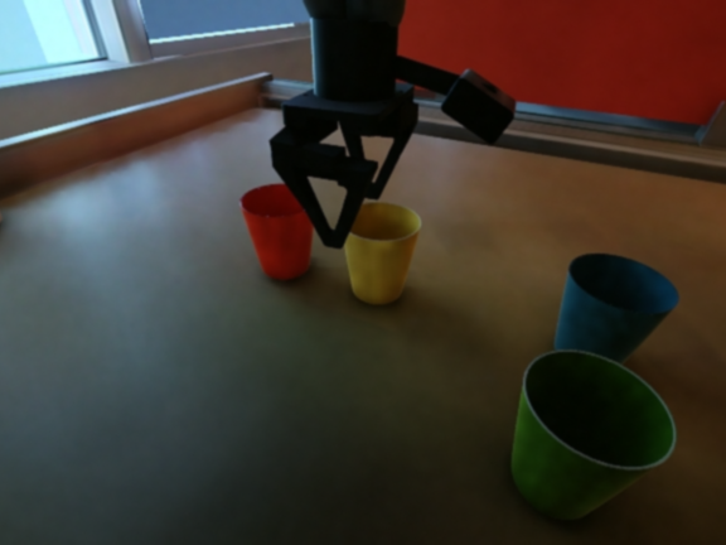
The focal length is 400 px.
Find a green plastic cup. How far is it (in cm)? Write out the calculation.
Pixel: (599, 418)
Opposite edges: (511, 471), (642, 379)
Size in the image = √((642 − 511)² + (471 − 379)²) = 160 px
True size ≈ 9.9 cm
Distance = focal length × true size ÷ size in the image = 400 × 9.9 ÷ 160 = 24.8 cm
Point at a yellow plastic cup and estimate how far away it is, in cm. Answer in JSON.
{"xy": [387, 247], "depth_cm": 36.4}
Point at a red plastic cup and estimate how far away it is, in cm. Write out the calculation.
Pixel: (288, 232)
Opposite edges: (265, 185), (297, 276)
Size in the image = √((297 − 265)² + (276 − 185)²) = 96 px
True size ≈ 10.6 cm
Distance = focal length × true size ÷ size in the image = 400 × 10.6 ÷ 96 = 44.2 cm
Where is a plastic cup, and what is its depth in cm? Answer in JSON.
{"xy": [632, 292], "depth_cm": 35.1}
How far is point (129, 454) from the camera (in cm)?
28.3
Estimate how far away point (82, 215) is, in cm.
55.5
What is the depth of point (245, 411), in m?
0.313
